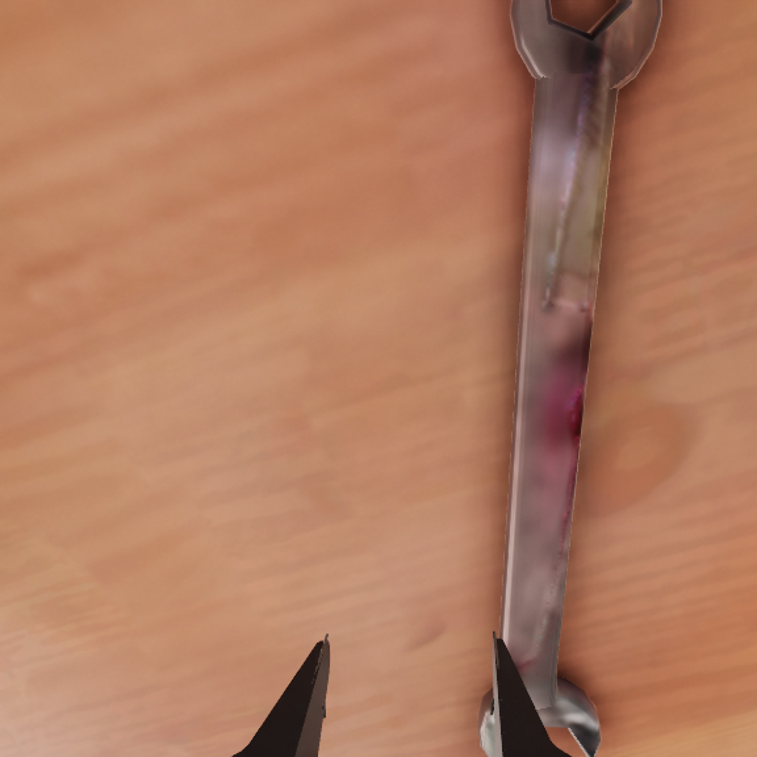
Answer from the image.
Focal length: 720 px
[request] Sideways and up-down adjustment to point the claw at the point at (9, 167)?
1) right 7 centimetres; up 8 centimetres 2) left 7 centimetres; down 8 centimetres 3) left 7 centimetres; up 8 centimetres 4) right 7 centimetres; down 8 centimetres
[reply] 3
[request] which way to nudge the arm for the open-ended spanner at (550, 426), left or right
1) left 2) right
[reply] 2
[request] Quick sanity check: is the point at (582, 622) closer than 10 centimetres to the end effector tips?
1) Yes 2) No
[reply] 1
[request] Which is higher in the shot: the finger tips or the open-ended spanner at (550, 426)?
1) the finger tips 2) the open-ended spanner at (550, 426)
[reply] 2
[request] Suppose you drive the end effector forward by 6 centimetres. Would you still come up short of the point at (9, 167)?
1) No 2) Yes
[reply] 1
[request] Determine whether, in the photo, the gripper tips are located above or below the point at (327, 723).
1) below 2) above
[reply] 2
